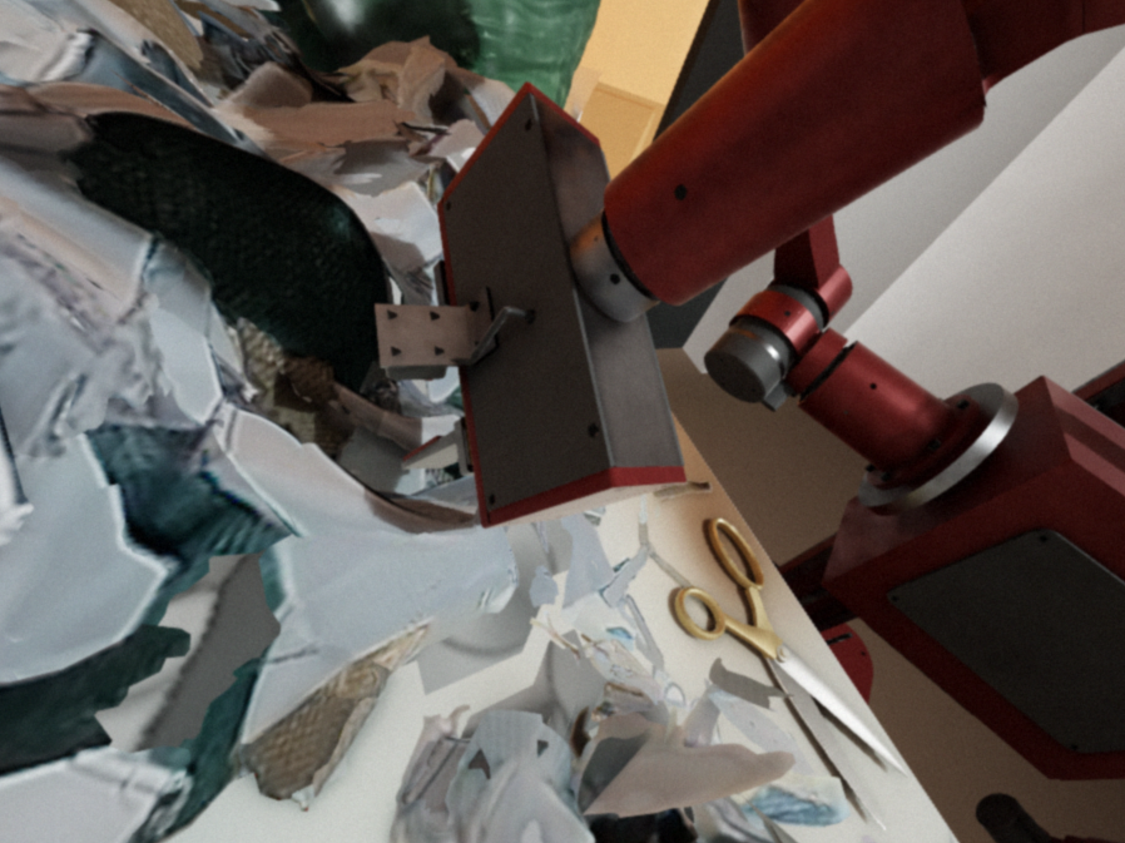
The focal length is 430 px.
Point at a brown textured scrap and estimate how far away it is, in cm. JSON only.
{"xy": [318, 747], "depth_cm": 21.4}
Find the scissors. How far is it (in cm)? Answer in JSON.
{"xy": [761, 636], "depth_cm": 33.8}
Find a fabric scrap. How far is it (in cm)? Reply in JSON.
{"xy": [315, 383], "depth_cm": 22.2}
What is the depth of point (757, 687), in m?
0.201
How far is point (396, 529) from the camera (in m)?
0.198
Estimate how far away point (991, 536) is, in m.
0.394
